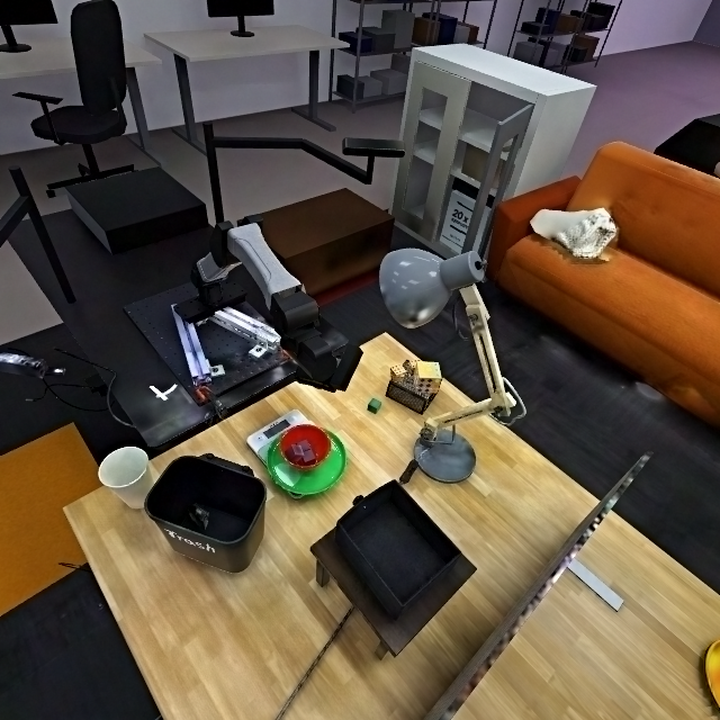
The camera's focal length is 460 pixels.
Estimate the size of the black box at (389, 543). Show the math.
True size ≈ 17.6 cm
Opposite edges: (352, 502), (431, 589)
Apparent size = √((431 - 352)² + (589 - 502)²) = 118 px
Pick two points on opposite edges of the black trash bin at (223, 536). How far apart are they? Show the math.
True size ≈ 21.0 cm
Opposite edges: (152, 487), (264, 529)
Apparent size = √((264 - 152)² + (529 - 487)²) = 120 px
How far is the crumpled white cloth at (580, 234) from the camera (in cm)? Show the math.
True size ≈ 40.9 cm
Opposite edges: (540, 234), (616, 234)
Apparent size = 616 - 540 = 76 px
Depth = focal length × true size / apparent size = 460 × 40.9 / 76 = 247.6 cm
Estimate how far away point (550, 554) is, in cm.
95.5
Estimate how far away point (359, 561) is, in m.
0.724
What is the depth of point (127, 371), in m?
1.194
